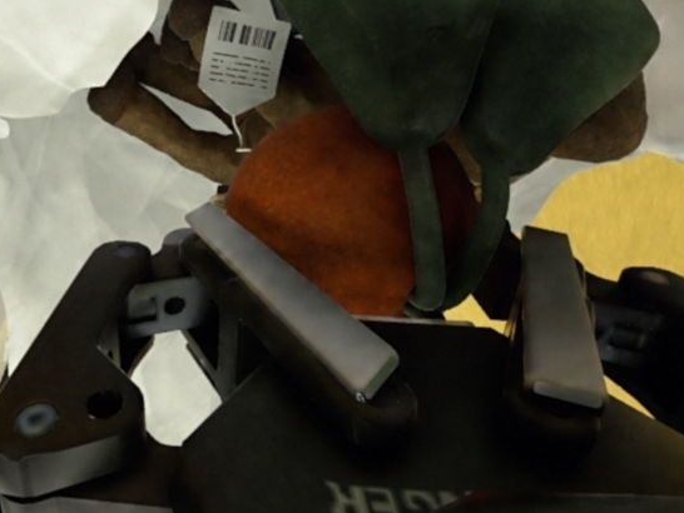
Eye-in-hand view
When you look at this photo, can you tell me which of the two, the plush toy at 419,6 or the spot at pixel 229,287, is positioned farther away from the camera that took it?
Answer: plush toy at 419,6
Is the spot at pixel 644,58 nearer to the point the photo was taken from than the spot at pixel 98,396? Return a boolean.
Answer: false
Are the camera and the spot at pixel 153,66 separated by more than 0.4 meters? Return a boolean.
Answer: false
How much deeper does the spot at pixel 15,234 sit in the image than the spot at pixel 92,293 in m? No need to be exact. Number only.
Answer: 0.09
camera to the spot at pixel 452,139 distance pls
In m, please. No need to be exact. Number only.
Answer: 0.20
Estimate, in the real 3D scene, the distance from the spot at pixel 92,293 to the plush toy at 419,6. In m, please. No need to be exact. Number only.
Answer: 0.10
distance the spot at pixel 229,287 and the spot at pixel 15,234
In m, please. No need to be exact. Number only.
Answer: 0.14
